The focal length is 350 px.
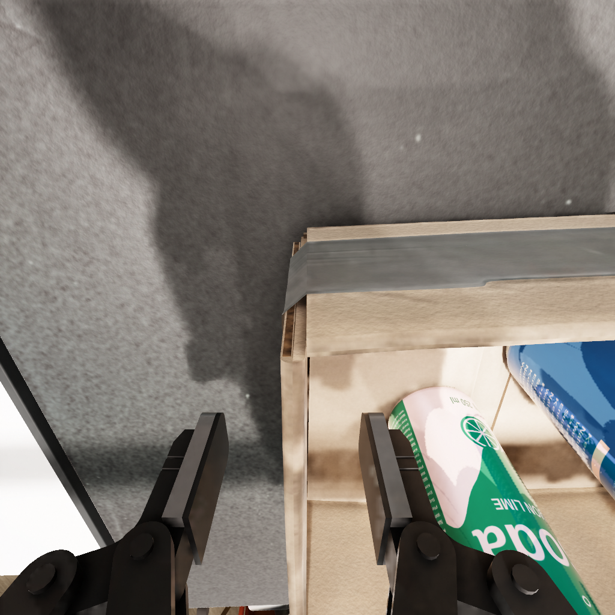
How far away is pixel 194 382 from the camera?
205 millimetres

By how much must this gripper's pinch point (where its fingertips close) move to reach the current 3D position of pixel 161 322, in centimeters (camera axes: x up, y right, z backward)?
(3.7, -7.3, -6.7)

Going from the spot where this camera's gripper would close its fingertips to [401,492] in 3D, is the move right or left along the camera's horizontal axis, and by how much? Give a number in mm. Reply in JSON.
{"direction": "right", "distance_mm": 30}

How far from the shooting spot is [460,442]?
0.527 ft

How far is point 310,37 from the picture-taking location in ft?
0.422

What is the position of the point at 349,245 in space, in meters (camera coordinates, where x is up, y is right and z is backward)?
(0.023, 0.016, -0.131)

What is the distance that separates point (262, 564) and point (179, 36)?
0.367 m

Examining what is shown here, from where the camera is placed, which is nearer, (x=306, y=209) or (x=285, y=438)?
(x=285, y=438)

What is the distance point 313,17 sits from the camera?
0.126 m

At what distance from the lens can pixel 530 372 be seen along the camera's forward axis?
16.5 cm

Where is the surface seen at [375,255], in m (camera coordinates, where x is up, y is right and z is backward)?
(0.018, 0.024, -0.121)

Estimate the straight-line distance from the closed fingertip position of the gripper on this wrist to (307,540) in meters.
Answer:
0.142

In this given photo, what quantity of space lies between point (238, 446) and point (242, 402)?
39 mm

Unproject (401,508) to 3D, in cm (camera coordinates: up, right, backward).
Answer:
(-5.0, 2.3, -8.7)

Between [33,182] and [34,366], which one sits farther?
[34,366]

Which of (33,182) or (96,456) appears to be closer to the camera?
(33,182)

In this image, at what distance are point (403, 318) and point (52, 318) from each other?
0.611ft

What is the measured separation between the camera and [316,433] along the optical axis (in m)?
0.215

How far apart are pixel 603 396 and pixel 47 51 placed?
0.244m

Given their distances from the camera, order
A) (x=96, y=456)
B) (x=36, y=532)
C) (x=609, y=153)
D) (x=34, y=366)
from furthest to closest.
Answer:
(x=36, y=532)
(x=96, y=456)
(x=34, y=366)
(x=609, y=153)

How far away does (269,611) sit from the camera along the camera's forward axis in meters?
1.416

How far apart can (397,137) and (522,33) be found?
0.055 metres

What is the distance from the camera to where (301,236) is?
16.4 centimetres

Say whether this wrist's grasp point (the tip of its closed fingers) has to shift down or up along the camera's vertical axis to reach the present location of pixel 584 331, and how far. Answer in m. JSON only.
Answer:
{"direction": "up", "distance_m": 0.040}

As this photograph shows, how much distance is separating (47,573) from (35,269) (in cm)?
14.7

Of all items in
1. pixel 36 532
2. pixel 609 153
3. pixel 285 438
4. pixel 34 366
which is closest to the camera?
pixel 285 438

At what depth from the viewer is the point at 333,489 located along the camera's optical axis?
0.779 feet
